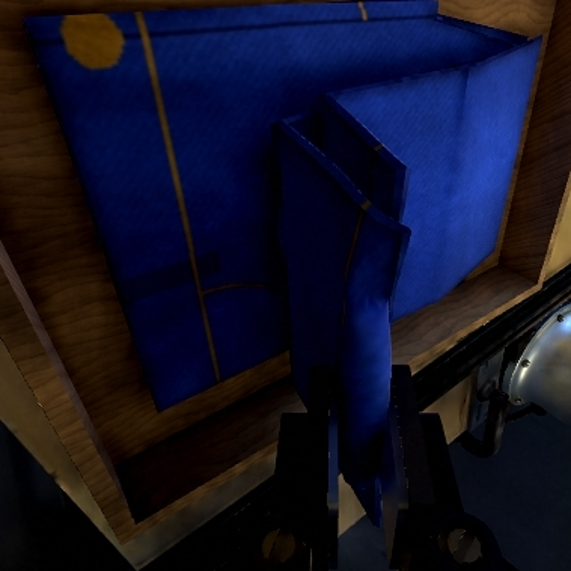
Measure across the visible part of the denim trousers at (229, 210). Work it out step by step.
Actual span ≈ 17.6 cm
Edges: (156, 408), (307, 3)
Apparent span = sqrt((307 - 156)^2 + (408 - 3)^2) = 432 px
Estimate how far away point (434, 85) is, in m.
0.189
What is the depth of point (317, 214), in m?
0.139
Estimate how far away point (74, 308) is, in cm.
16.9
